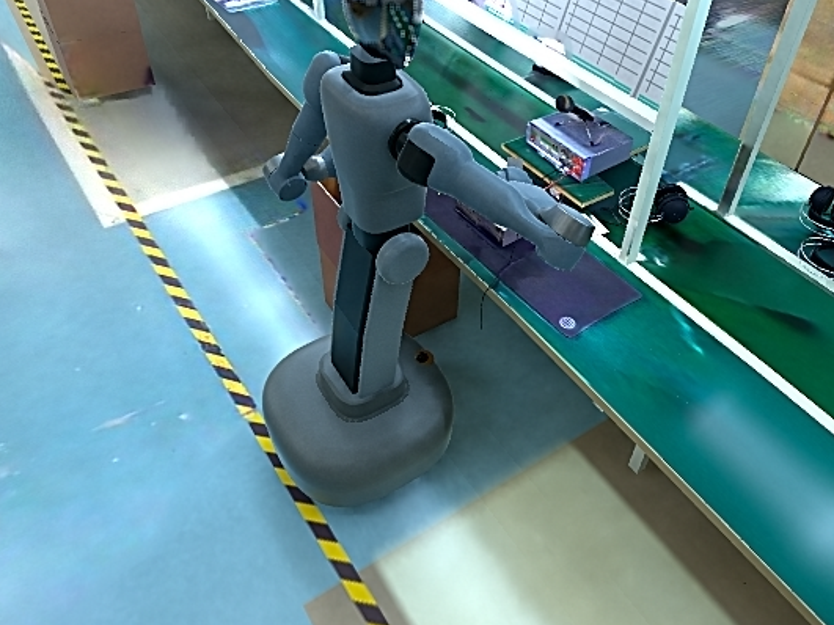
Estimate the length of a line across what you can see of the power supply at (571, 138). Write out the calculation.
Actual size ≈ 29.6 cm
Endpoints: (538, 119), (614, 164)
Size in pixels = √((614 − 538)² + (164 − 119)²) = 88 px
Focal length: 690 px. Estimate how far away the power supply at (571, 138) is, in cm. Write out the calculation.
Distance = focal length × actual size ÷ size in pixels = 690 × 29.6 ÷ 88 = 232.1 cm
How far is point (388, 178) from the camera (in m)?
1.577
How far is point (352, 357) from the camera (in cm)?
199.3
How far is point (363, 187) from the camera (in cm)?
160.3
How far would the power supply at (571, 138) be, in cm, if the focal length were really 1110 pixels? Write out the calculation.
Distance = focal length × actual size ÷ size in pixels = 1110 × 29.6 ÷ 88 = 373.4 cm
